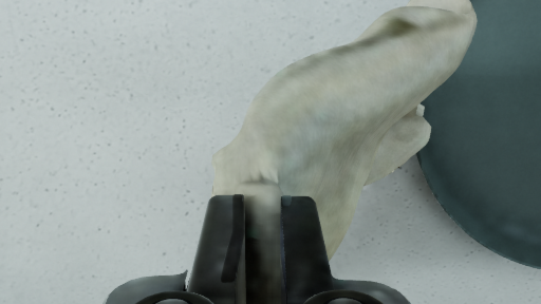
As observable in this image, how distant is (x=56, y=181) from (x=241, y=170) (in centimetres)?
34.8

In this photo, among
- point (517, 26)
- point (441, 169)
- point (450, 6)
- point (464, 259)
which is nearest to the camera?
point (450, 6)

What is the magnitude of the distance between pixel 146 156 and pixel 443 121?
0.202 m

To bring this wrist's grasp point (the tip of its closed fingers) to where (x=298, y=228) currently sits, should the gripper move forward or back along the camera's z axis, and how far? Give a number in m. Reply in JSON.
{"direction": "back", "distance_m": 0.019}

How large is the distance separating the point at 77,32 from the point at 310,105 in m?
0.300

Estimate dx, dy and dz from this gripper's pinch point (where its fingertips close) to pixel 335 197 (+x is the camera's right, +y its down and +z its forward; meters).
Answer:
(0.019, -0.005, 0.053)

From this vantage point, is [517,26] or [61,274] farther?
[61,274]

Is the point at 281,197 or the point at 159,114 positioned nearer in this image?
the point at 281,197

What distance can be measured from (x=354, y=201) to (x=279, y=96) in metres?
0.057

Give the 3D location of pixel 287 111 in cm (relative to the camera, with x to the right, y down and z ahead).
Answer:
(0.4, -0.9, 14.4)

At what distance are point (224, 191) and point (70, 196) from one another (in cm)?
34.8

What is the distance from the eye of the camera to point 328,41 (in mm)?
414

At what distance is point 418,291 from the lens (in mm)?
474

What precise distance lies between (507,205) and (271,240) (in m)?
0.369

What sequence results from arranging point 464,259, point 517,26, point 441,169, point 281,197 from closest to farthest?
1. point 281,197
2. point 517,26
3. point 441,169
4. point 464,259

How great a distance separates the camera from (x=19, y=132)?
432 mm

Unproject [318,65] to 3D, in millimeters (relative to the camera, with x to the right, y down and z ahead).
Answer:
(12, -22, 162)

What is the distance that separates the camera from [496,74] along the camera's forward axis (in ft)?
1.356

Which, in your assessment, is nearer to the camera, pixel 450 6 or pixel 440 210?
pixel 450 6

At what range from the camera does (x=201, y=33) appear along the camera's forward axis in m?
0.412

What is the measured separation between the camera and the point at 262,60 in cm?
41.8

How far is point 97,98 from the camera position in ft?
1.394

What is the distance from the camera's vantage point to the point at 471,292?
0.474 meters

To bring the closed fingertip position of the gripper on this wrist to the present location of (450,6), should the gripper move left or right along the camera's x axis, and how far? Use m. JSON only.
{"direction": "right", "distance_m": 0.061}

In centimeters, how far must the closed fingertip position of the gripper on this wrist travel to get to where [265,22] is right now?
30.5

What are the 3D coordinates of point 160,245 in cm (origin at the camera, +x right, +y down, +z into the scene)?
(-8.0, 6.8, 46.0)

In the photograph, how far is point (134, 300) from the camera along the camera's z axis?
0.088 metres
